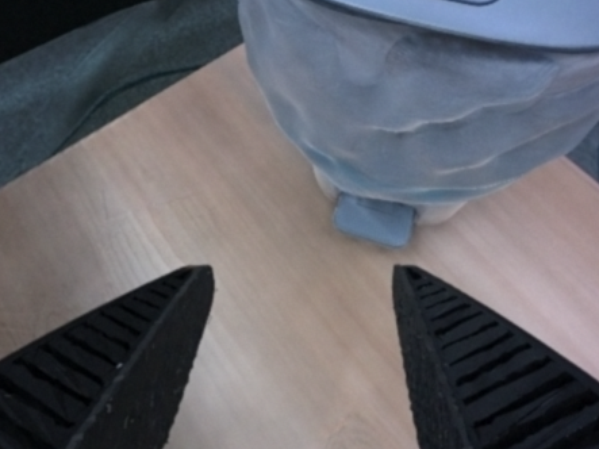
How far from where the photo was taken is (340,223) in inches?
12.38

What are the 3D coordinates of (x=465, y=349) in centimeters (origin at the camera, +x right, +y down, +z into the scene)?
(2.8, 2.0, 6.1)

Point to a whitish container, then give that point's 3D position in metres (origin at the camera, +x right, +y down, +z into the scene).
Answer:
(417,100), at (0.047, -0.049, 0.137)

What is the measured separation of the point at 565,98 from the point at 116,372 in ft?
0.548

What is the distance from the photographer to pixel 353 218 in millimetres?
316

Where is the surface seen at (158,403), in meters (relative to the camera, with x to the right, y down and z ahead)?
(-0.025, 0.032, 0.073)

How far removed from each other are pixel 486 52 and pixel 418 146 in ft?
0.210

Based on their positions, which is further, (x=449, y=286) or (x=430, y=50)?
(x=430, y=50)

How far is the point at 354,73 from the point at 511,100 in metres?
0.064

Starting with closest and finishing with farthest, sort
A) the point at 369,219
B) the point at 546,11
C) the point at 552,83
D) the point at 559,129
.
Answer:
1. the point at 546,11
2. the point at 552,83
3. the point at 559,129
4. the point at 369,219

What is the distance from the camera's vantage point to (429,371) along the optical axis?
0.201ft

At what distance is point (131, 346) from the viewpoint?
67 mm

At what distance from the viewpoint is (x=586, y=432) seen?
50 millimetres

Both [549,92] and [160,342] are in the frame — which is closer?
[160,342]

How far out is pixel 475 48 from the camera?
0.115 metres

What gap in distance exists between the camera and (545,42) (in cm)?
10.3

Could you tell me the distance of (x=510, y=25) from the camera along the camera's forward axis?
0.105 meters

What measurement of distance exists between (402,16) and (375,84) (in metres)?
0.044
